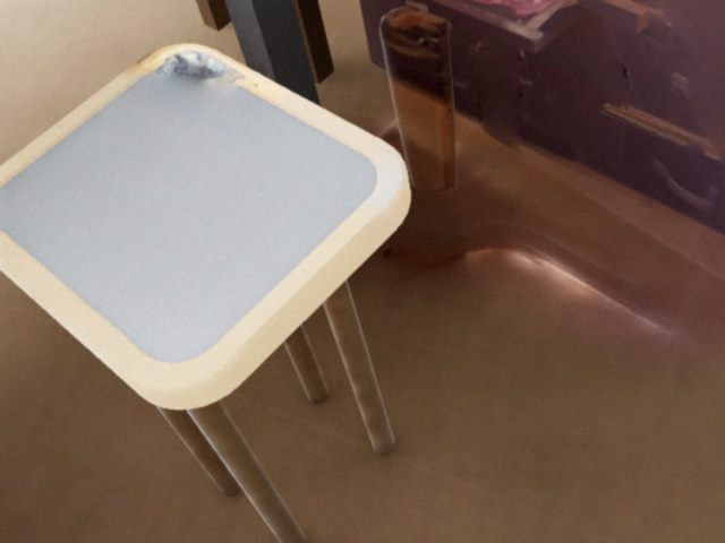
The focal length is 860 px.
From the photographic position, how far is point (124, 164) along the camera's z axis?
2.877ft

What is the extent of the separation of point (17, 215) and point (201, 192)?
0.189 metres

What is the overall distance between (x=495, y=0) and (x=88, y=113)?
0.538 meters

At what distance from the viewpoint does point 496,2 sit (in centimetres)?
112.1

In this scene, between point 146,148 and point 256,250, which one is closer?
point 256,250

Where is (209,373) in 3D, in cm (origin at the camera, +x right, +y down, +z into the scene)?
(-12.6, 8.4, 71.1)

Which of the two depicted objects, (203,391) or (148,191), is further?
(148,191)

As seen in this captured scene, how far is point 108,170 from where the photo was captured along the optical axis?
87.6 centimetres

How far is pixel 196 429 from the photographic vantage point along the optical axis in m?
1.049

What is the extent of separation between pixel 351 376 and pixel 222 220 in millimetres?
300

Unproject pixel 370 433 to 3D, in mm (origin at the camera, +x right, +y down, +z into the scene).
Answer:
(11, 218, 1157)

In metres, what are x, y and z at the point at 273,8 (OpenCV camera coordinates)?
(-0.103, -0.304, 0.997)

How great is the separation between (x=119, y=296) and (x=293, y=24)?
0.433 meters

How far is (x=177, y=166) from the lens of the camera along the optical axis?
863mm

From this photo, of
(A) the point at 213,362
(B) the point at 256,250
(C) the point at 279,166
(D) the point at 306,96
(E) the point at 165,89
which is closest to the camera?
(A) the point at 213,362

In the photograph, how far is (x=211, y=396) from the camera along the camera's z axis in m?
0.726

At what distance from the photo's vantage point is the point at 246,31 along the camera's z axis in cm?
102.5

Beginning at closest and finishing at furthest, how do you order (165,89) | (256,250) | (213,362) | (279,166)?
(213,362) → (256,250) → (279,166) → (165,89)

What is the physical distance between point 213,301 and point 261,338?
0.061 meters

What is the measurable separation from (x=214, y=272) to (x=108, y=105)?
278 millimetres

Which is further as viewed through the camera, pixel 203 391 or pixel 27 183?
pixel 27 183

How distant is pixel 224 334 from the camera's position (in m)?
0.736

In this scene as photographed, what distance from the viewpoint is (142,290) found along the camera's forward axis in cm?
77.8
